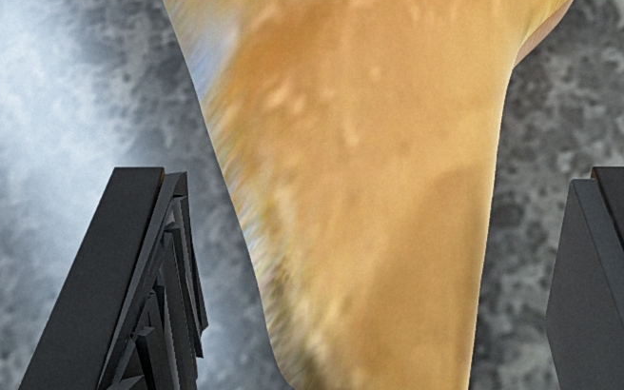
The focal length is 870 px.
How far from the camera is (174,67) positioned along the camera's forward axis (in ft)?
0.685

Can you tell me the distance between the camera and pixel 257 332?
183 millimetres

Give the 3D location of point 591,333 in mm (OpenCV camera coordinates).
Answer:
(33, 16, 102)

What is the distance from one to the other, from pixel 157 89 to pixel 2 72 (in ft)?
0.129

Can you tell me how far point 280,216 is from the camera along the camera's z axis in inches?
5.58

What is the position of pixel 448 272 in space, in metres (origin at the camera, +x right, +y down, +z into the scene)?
(0.023, 0.013, 0.144)

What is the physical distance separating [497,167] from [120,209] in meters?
0.106

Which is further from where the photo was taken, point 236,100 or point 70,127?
point 70,127

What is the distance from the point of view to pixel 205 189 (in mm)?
196

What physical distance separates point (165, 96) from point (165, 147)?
1.3 cm

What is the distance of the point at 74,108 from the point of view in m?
0.207

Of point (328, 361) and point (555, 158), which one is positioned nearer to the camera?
point (328, 361)

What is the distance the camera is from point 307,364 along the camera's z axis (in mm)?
145

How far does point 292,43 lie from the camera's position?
0.140 meters

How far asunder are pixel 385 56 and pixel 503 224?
0.062m

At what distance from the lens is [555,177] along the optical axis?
7.41 inches
